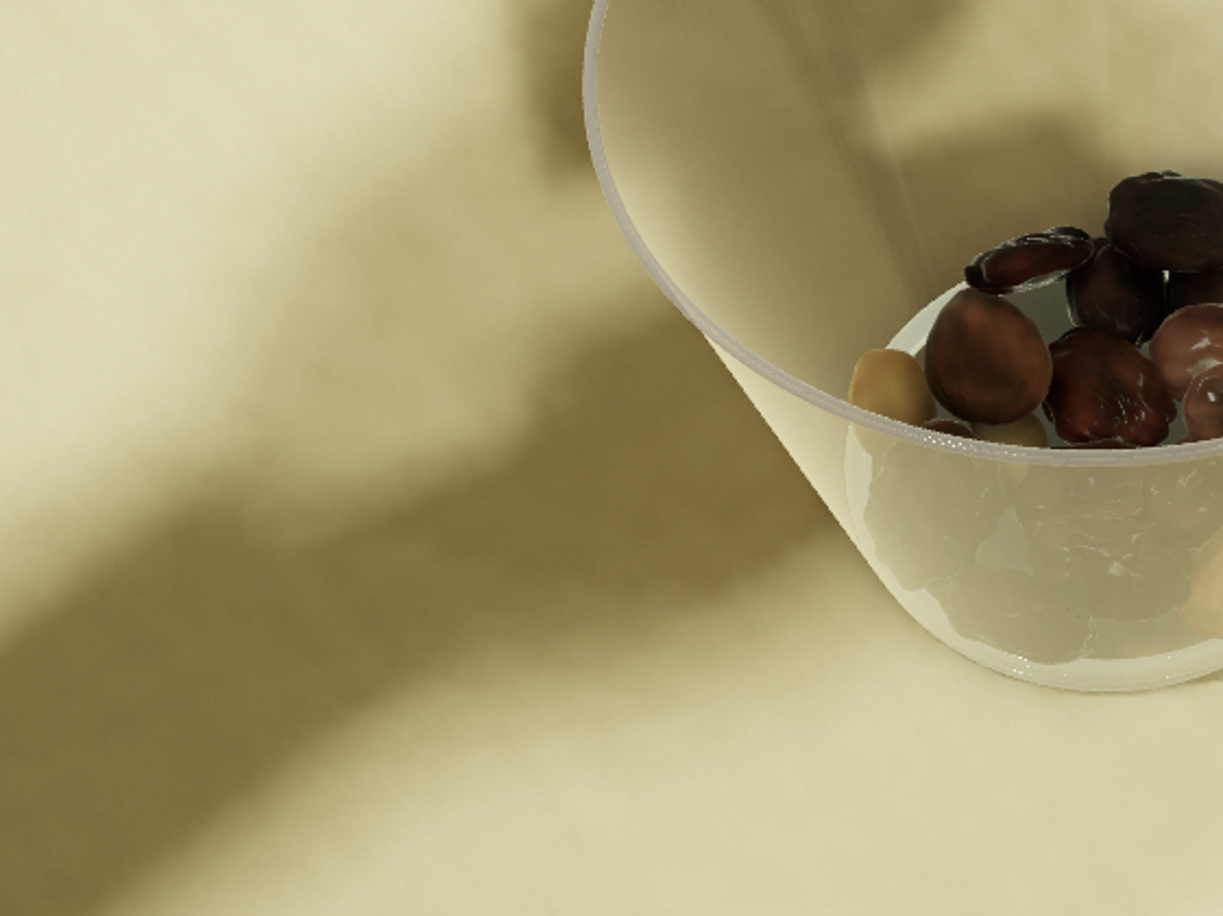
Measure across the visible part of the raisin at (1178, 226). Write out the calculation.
Physical size ≈ 1.0 cm
Endpoints: (1175, 270), (1182, 174)
Size in the image = √((1182 − 1175)² + (270 − 174)²) = 96 px
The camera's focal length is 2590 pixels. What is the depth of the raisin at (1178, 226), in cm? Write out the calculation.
Depth = focal length × physical size / size in the image = 2590 × 1.0 / 96 = 27.0 cm
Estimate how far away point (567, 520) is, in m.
0.281
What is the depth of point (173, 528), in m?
0.286
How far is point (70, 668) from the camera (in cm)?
27.7
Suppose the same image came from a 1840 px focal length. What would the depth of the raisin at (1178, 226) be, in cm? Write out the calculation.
Depth = focal length × physical size / size in the image = 1840 × 1.0 / 96 = 19.2 cm
